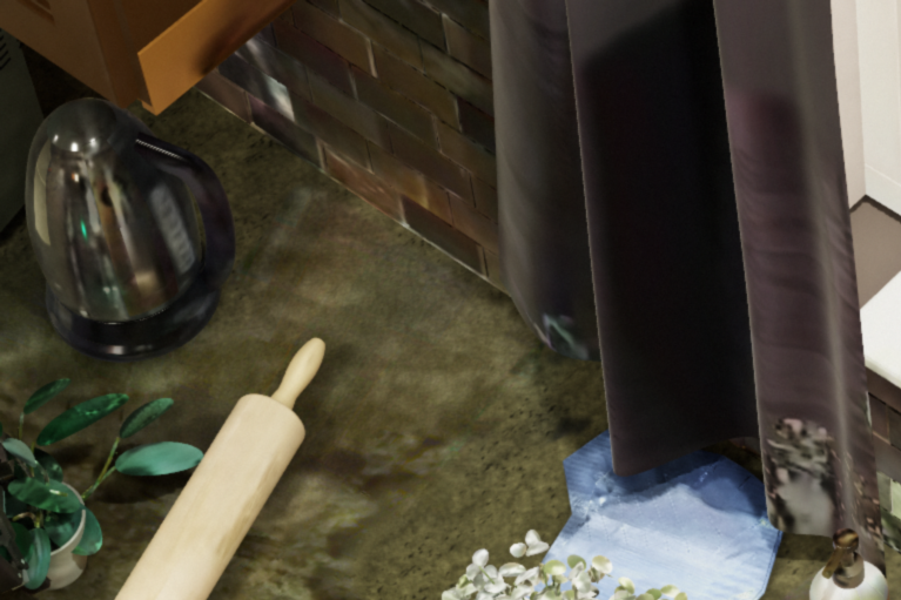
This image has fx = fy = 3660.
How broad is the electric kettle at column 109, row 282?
Around 0.6 feet across.
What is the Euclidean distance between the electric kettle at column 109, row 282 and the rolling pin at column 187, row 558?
I'd say 0.9 feet.
